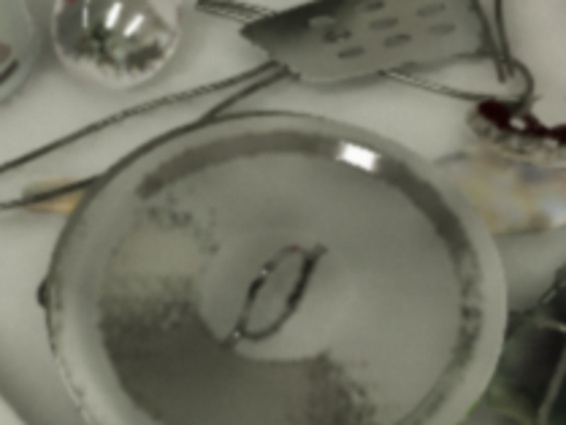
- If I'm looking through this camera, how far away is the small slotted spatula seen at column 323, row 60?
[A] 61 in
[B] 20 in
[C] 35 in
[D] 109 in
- B
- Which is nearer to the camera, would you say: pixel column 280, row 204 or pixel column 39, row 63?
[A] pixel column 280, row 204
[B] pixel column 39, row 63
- A
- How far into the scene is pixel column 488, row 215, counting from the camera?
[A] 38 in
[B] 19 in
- B
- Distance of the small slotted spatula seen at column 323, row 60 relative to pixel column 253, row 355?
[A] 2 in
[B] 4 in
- B
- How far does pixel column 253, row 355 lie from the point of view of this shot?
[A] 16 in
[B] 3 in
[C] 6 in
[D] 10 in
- A
